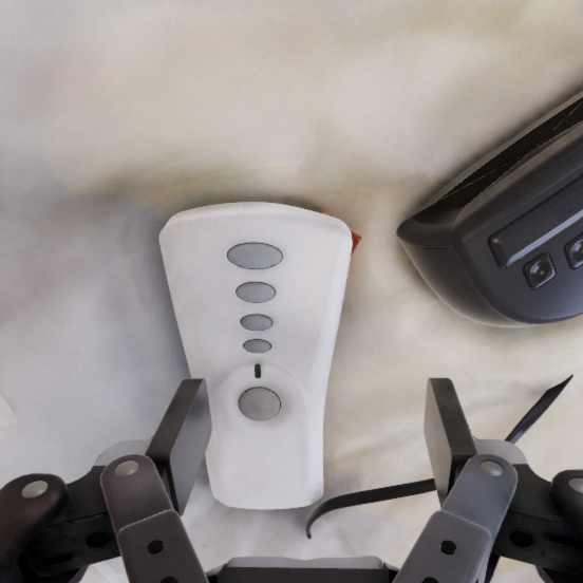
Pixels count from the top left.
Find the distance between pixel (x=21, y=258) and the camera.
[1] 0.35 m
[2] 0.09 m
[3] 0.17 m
[3]
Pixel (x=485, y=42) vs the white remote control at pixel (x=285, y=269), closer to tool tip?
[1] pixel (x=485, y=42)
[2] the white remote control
[2]
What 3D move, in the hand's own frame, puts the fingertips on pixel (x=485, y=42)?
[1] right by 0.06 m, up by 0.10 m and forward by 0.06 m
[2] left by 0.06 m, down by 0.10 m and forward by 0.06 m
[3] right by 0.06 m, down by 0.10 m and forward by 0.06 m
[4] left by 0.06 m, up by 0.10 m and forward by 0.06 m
[1]
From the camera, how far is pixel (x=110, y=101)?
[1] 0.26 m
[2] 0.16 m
[2]
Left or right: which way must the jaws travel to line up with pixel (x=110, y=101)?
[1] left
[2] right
[1]
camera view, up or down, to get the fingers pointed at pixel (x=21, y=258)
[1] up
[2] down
[1]
